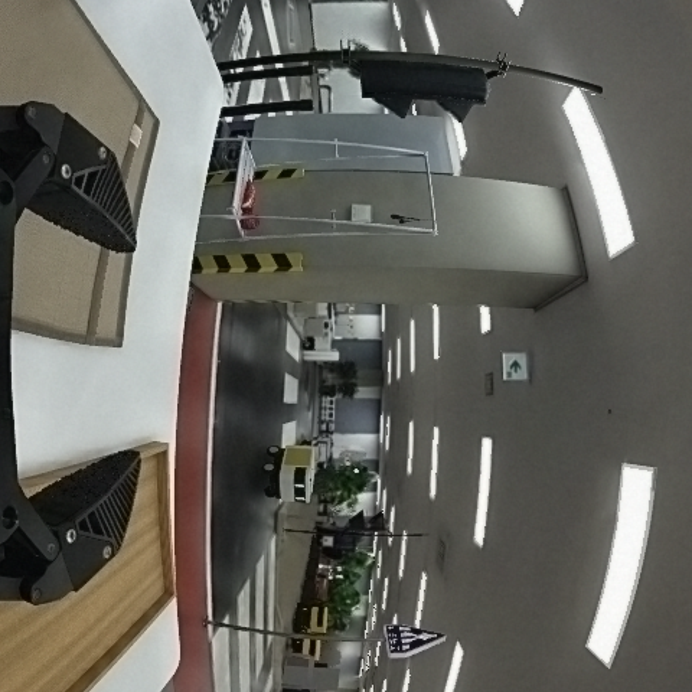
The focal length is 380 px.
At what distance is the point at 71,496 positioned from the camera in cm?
10.2

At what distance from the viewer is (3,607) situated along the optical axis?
16.3cm

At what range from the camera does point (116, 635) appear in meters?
0.31

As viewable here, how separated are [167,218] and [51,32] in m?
0.33

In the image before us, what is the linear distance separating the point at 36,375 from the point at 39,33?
320 millimetres

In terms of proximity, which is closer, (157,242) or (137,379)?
(137,379)

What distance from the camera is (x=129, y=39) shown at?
1.004 feet

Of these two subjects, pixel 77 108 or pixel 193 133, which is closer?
pixel 77 108

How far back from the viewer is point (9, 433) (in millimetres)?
54

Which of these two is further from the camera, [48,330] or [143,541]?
[143,541]

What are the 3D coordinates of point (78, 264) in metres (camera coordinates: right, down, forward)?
(-0.266, -0.080, 0.304)

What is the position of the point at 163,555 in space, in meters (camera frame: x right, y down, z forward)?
(-0.265, 0.322, 0.462)

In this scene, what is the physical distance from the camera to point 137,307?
436 millimetres

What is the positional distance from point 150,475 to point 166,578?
0.18 meters

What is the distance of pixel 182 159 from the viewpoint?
0.52 m

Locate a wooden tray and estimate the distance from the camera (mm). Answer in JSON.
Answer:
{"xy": [169, 573], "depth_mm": 460}

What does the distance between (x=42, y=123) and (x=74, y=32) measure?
0.34 meters

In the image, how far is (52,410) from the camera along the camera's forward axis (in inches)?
10.88
